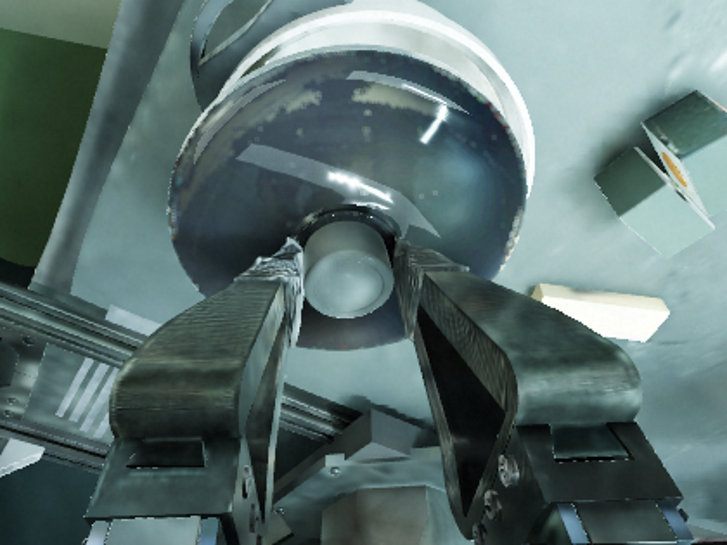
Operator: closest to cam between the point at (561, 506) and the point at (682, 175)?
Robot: point at (561, 506)
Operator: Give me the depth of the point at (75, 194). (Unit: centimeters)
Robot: 24.0
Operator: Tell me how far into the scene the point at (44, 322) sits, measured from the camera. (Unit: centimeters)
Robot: 27.7
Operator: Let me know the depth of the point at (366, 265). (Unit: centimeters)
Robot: 13.2
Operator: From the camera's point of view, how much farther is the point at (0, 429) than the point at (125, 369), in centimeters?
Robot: 30.0
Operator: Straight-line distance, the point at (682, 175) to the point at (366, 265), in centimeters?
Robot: 15.4
